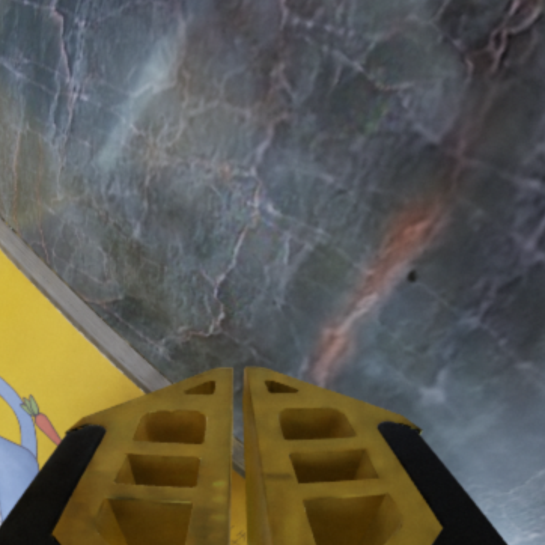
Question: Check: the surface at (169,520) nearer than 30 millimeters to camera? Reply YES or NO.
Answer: NO

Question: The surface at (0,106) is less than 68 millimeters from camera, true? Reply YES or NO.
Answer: NO

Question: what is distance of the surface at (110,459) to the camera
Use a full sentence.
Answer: Judging by eye, the surface at (110,459) is 54 millimeters from the camera.

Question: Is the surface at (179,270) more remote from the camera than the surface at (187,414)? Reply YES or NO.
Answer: YES

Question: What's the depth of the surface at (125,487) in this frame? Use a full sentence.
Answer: The camera sees the surface at (125,487) at a depth of 48 millimeters.

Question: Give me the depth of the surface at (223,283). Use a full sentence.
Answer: Looking through the camera, the surface at (223,283) is about 105 millimeters away.

